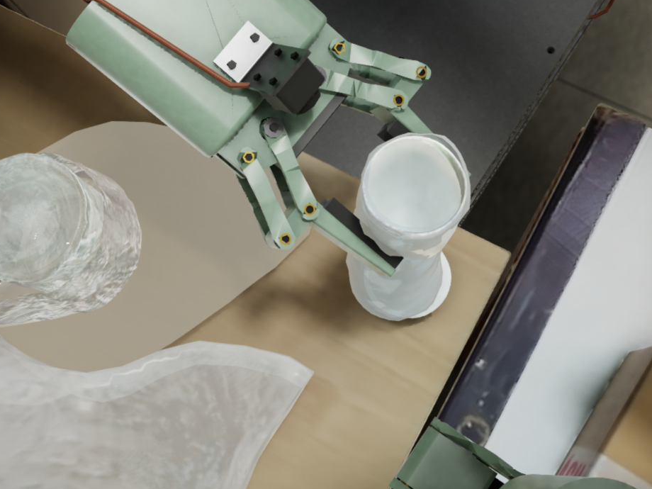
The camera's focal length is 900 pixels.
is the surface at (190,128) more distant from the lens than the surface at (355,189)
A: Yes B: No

B

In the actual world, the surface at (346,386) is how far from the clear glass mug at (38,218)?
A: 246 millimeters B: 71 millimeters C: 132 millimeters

A

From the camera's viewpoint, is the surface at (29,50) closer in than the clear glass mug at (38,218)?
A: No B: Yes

A

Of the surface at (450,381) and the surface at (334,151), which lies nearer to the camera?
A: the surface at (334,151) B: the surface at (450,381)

A

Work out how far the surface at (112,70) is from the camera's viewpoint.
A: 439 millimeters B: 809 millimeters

A

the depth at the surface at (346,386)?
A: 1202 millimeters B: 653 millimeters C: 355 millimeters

B

